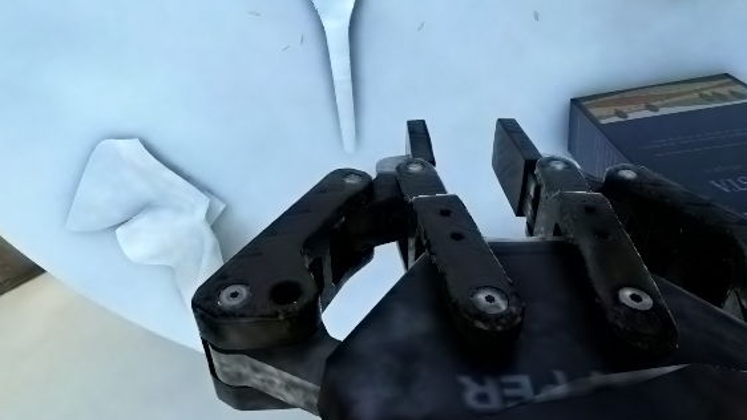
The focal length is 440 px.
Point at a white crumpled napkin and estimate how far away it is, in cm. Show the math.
Location: (140, 180)
Edges: (126, 255), (179, 176)
Size in pixels = sqrt((179 - 126)**2 + (255 - 176)**2) = 95 px
Real size ~ 6.8 cm
Depth = focal length * real size / size in pixels = 440 * 6.8 / 95 = 31.5 cm
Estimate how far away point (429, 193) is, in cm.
11.3
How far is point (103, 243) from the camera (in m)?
0.337
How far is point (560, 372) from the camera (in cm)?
7.0
